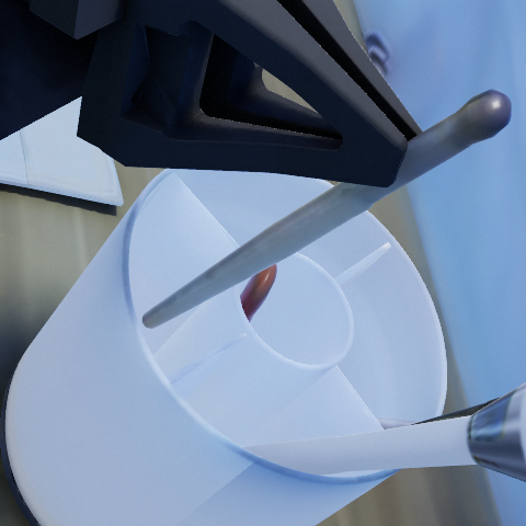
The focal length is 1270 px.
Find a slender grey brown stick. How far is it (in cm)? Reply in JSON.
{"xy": [453, 140], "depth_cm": 30.7}
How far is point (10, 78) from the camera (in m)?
0.327
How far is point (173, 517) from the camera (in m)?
0.397
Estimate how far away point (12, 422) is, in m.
0.436
